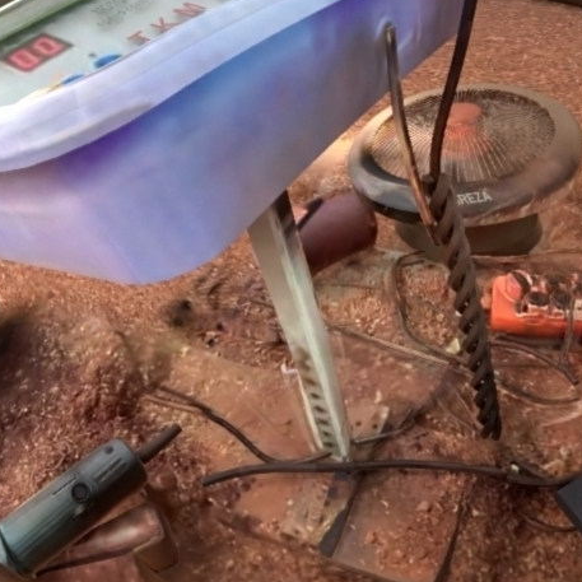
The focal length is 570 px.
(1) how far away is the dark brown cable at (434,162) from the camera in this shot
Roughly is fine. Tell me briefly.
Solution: The distance from the camera to the dark brown cable at (434,162) is 33 cm.
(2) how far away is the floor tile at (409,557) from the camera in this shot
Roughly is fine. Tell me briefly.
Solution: The distance from the camera to the floor tile at (409,557) is 49 cm.
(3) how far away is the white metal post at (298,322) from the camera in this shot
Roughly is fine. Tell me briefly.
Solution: The distance from the camera to the white metal post at (298,322) is 45 cm.
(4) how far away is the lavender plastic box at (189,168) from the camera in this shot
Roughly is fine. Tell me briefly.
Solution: The distance from the camera to the lavender plastic box at (189,168) is 15 cm.
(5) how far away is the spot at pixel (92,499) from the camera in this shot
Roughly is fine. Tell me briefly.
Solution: The distance from the camera to the spot at pixel (92,499) is 50 cm.
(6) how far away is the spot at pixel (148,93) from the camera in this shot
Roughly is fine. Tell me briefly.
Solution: The distance from the camera to the spot at pixel (148,93) is 12 cm.
